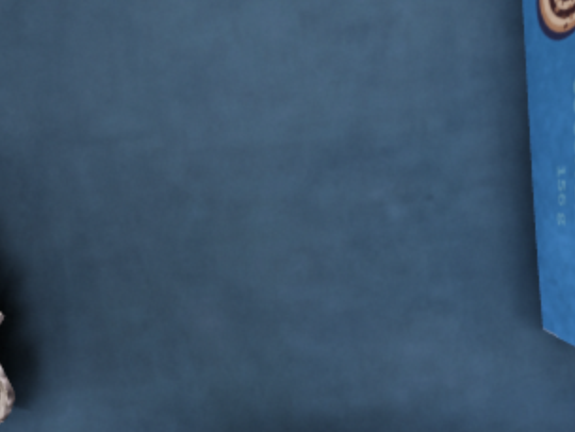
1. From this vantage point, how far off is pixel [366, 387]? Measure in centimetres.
Estimated at 20 centimetres.
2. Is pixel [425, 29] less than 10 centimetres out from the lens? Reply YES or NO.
NO
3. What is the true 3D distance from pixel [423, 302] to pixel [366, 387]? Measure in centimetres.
Around 4 centimetres, point to point.
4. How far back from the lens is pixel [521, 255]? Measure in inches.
Estimated at 8 inches.
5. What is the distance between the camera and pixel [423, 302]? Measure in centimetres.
Somewhere near 20 centimetres.
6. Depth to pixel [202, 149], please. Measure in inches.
Somewhere near 8 inches.
